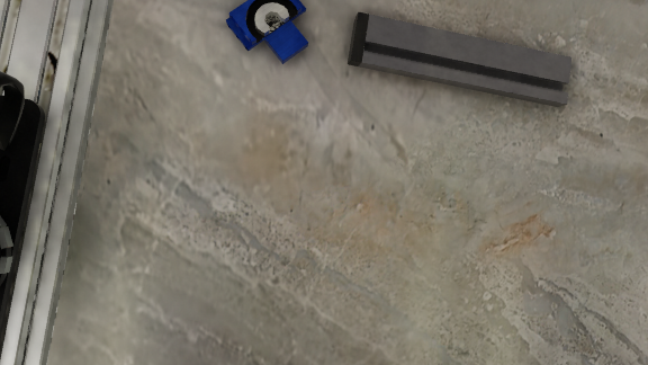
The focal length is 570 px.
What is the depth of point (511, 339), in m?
0.39
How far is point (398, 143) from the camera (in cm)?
39.7
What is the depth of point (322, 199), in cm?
38.4
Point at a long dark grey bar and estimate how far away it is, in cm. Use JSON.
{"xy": [546, 85], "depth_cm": 41.3}
